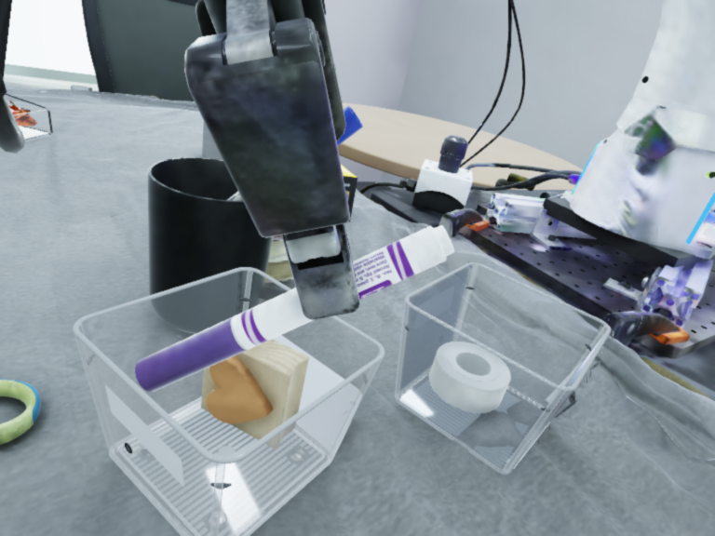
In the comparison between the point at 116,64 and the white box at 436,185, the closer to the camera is the white box at 436,185.
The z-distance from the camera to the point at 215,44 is 0.095 m.
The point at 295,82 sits 0.095 m from the camera.
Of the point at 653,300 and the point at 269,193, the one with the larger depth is the point at 653,300.
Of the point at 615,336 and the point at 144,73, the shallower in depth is the point at 615,336.
